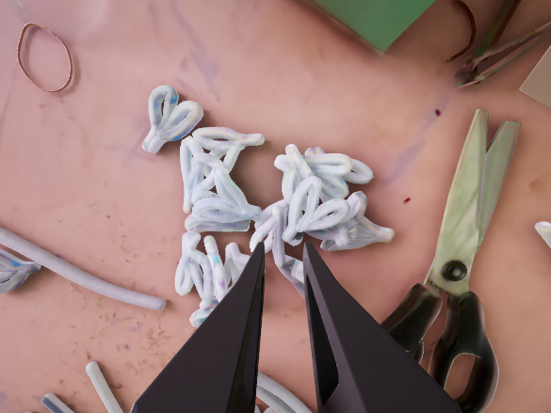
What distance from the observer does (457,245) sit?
134 mm

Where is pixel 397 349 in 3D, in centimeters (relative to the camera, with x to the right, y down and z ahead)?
(3.0, 3.5, 5.4)

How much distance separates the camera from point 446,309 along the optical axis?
151mm

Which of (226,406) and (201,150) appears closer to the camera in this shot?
(226,406)

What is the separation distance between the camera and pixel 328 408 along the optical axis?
0.071 meters

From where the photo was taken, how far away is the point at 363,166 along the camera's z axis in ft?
0.415

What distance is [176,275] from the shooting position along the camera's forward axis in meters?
0.142

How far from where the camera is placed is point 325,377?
0.086 m

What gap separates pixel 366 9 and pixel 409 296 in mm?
163

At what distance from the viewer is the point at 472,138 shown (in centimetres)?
12.1

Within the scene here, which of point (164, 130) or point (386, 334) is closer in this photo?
point (386, 334)

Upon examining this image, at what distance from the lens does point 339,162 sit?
12.0 centimetres

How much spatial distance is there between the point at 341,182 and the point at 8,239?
20.3 cm

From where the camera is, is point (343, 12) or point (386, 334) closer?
point (386, 334)

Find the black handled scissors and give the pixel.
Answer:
(467, 195)

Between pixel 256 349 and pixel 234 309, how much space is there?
0.121 ft

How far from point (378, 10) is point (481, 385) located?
0.797ft

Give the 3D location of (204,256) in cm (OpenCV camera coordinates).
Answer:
(-4.3, 3.1, 13.4)
